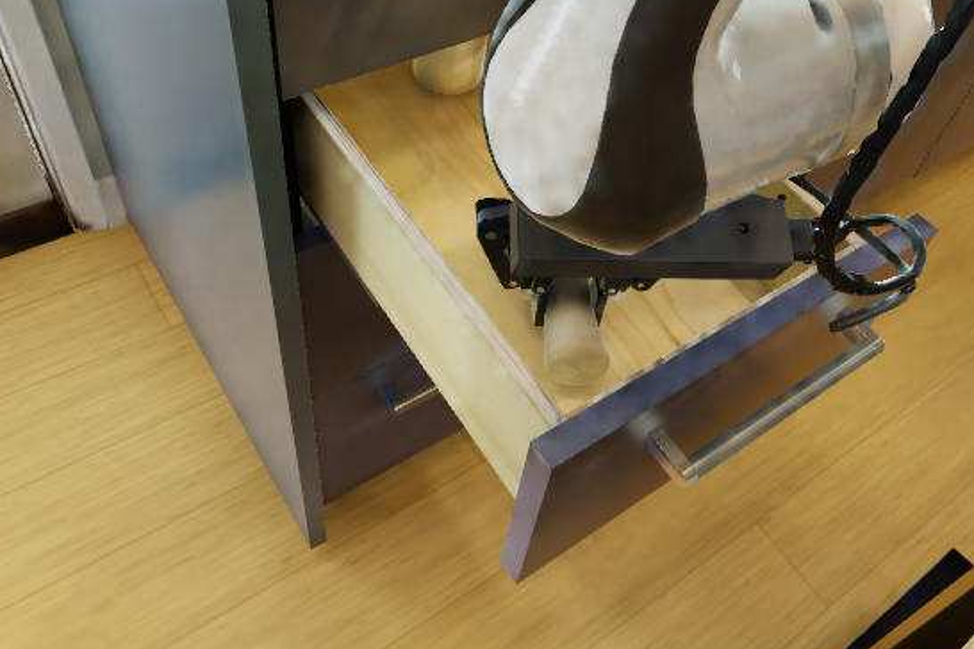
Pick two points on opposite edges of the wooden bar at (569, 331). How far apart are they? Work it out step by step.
True size ≈ 3.5 cm
Edges: (544, 331), (598, 331)
Size in the image = 598 - 544 = 54 px
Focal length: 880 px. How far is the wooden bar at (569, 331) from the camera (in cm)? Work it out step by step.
Depth = focal length × true size / size in the image = 880 × 3.5 / 54 = 57.0 cm
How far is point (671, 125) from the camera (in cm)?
26.4
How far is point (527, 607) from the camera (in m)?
1.077
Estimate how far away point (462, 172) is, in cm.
70.1
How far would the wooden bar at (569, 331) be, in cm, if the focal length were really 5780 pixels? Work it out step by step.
Depth = focal length × true size / size in the image = 5780 × 3.5 / 54 = 374.6 cm
